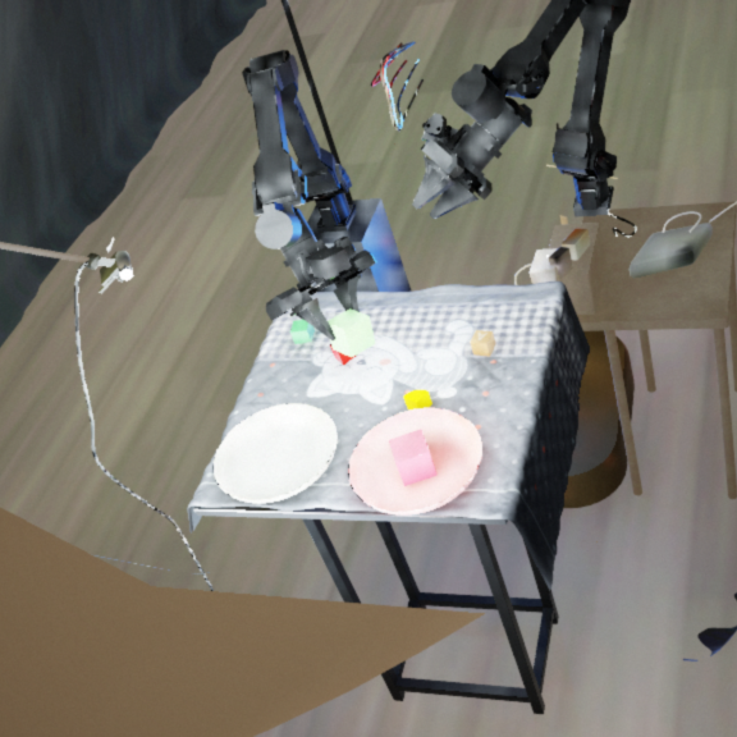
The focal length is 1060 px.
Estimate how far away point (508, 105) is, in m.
1.585
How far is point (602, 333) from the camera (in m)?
2.572
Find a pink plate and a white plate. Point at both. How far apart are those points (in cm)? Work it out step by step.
Pink plate: at (371, 477), depth ≈ 154.3 cm
White plate: at (274, 444), depth ≈ 165.2 cm
Gap across the image ≈ 15.8 cm
Depth gap = 165.2 − 154.3 = 10.9 cm
Total distance = √(gap across the image² + depth gap²) = √(15.8² + 10.9²) = 19.2 cm
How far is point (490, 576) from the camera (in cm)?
173.7
